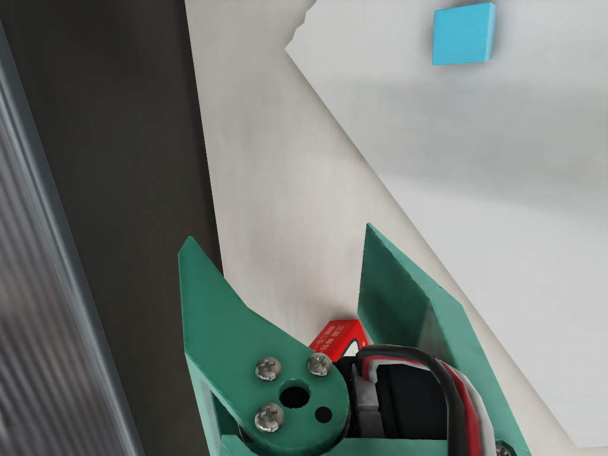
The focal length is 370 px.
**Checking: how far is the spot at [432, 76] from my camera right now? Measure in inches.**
6.8 inches

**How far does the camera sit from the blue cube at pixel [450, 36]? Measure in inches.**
5.7 inches

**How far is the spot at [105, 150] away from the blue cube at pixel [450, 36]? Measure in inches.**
7.5 inches

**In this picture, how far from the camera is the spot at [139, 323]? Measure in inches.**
10.4 inches

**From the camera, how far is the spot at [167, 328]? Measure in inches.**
11.3 inches

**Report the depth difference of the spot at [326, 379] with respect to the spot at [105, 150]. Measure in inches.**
-5.8 inches

